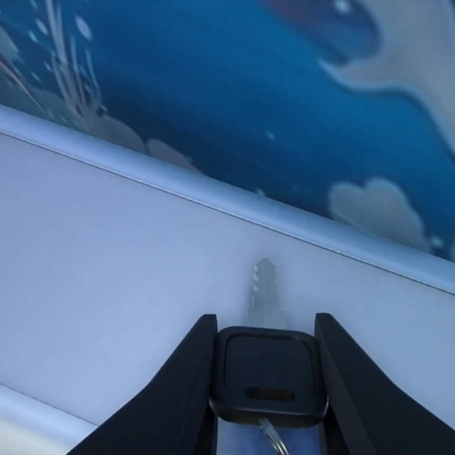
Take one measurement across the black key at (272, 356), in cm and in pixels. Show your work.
True size ≈ 2.2 cm
Edges: (222, 329), (325, 385)
Size in pixels = √((325 - 222)² + (385 - 329)²) = 117 px
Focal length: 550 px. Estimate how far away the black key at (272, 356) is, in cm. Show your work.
Depth = focal length × true size / size in pixels = 550 × 2.2 / 117 = 10.3 cm
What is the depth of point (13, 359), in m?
0.133
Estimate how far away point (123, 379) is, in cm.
13.2
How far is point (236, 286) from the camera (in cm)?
14.6
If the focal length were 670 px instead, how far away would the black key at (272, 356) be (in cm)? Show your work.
Depth = focal length × true size / size in pixels = 670 × 2.2 / 117 = 12.6 cm
